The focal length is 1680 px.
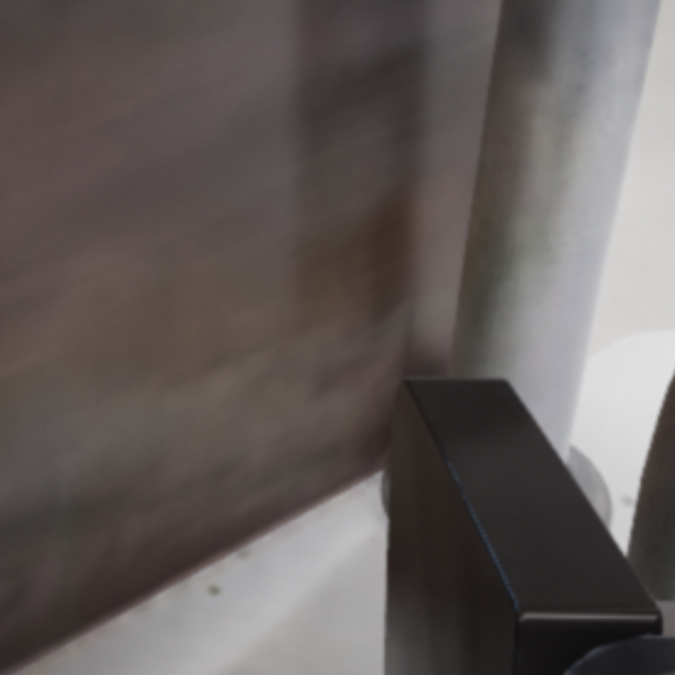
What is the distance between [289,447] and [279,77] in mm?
82

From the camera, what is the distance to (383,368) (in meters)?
0.331

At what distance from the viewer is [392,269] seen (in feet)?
1.040

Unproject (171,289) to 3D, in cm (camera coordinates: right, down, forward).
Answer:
(-2.7, -0.8, 27.8)

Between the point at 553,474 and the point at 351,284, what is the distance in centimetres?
21.6

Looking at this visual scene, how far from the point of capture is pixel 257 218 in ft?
0.931

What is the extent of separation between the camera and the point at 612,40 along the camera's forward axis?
0.856 ft

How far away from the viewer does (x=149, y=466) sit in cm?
29.7

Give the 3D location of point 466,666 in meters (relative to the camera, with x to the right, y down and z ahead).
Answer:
(0.007, 0.017, 0.090)

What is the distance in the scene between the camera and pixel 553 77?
0.266 meters

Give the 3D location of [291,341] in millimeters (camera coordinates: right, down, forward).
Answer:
(-8, 1, 307)

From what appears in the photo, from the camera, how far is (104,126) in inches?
9.83

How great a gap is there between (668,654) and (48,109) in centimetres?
18.1

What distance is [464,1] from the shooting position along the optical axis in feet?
0.958

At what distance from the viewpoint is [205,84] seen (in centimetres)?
26.0
